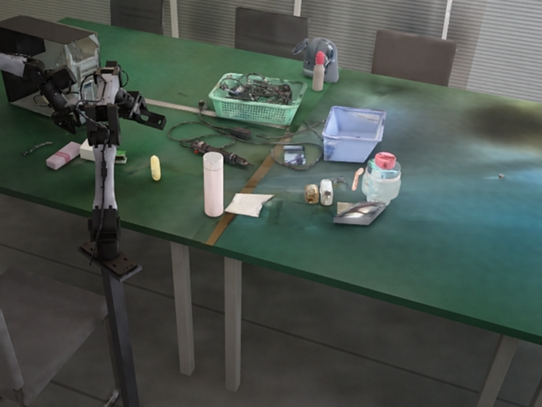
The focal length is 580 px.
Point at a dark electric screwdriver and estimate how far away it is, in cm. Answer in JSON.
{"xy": [200, 148], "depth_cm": 227.5}
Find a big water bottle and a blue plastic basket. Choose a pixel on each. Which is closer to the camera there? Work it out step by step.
Big water bottle: pixel (382, 184), depth ~ 195.6 cm
Blue plastic basket: pixel (360, 132), depth ~ 248.7 cm
Compare the depths: 195.6 < 248.7
Answer: big water bottle
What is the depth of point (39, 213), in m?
3.21
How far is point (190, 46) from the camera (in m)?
3.28
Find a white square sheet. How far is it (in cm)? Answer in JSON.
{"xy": [242, 200], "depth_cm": 202.9}
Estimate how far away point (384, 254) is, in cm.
181.9
